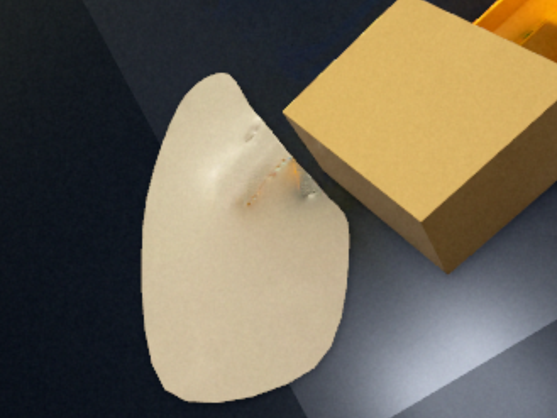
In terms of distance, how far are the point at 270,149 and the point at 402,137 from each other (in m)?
0.40

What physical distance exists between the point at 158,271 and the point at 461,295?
58.9 cm

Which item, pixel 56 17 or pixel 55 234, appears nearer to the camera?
pixel 55 234

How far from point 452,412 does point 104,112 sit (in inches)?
43.54

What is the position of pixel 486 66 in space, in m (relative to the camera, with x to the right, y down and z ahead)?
(0.282, -0.196, 0.906)

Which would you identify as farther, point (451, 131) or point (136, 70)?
point (136, 70)

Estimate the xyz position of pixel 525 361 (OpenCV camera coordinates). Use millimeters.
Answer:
(343, 219, 908)

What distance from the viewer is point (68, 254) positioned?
1.37m

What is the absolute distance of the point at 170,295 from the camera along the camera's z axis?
1.19 m

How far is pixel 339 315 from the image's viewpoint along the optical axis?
1.04 m

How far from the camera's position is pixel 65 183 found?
1487mm

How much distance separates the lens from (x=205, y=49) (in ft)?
4.87

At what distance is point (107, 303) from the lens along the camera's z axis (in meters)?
1.25

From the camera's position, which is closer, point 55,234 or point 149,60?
point 55,234

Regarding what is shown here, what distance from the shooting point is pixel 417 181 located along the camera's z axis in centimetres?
86.7

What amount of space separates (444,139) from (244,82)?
61.7 centimetres

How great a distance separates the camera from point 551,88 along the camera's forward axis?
854mm
